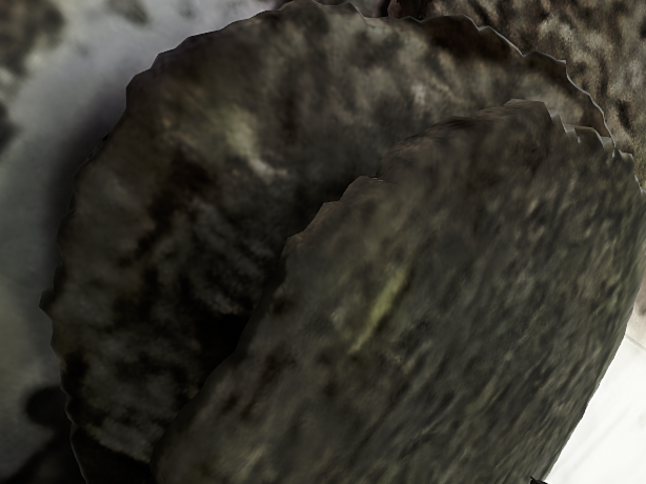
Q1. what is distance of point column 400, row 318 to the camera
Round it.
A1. 0.13 meters.

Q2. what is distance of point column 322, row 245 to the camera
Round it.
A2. 0.11 meters.

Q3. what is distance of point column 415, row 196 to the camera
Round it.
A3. 0.12 meters.

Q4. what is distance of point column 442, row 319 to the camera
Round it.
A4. 0.14 meters.

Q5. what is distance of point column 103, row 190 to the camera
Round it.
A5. 0.15 meters.

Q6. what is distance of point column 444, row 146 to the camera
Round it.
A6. 0.12 meters.

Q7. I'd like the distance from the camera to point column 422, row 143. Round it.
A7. 0.12 meters.

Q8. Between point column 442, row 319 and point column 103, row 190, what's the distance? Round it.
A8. 0.09 meters.

